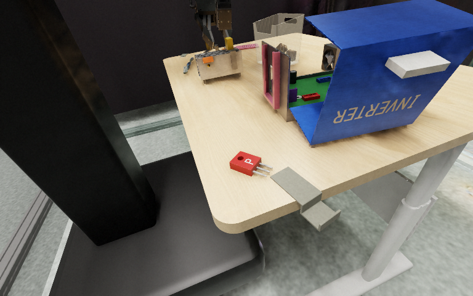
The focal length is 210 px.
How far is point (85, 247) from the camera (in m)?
0.622
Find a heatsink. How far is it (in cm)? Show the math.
Pixel: (220, 65)
Endpoints: (197, 69), (242, 60)
Size in pixels = sqrt((242 - 197)^2 + (69 - 60)^2) = 46 px
Actual size: about 11.2 cm
Distance = focal length * actual size / size in pixels = 210 * 11.2 / 46 = 51.1 cm
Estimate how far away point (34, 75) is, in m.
0.360
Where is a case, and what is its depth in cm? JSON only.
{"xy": [419, 58], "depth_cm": 19.6}
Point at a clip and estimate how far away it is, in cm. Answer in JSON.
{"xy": [228, 47], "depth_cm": 51.0}
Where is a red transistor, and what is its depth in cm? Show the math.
Pixel: (246, 166)
Endpoints: (232, 159), (269, 171)
Size in pixels = sqrt((269 - 232)^2 + (171 - 159)^2) = 39 px
Actual size: about 4.9 cm
Distance = focal length * actual size / size in pixels = 210 * 4.9 / 39 = 26.4 cm
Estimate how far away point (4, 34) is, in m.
0.322
